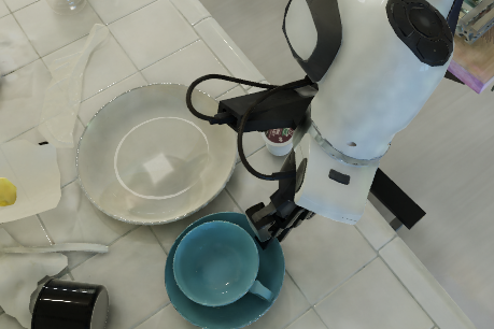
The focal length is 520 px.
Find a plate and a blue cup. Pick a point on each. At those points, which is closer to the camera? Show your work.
Plate: pixel (158, 173), depth ~ 73.1 cm
Blue cup: pixel (210, 275), depth ~ 66.4 cm
Depths: 66.4 < 73.1
Closer: blue cup
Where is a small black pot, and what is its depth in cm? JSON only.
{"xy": [88, 304], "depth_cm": 58.6}
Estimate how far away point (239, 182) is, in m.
0.737
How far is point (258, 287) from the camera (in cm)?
62.0
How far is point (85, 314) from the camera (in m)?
0.581
